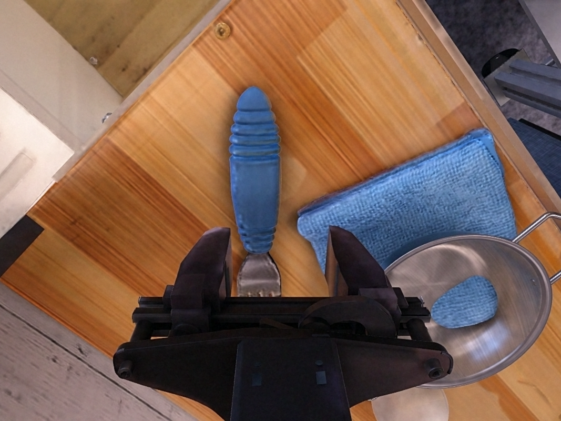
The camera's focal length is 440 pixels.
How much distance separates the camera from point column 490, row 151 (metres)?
Close to 0.218 metres.
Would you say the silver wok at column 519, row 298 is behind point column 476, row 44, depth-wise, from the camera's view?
No.
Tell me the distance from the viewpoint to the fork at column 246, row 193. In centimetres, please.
Estimated at 21.1 centimetres.
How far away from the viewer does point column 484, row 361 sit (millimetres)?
Around 247 millimetres.
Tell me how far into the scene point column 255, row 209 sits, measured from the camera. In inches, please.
Depth: 8.5 inches.
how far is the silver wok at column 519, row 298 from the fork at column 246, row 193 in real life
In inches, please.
It comes to 6.2 inches.
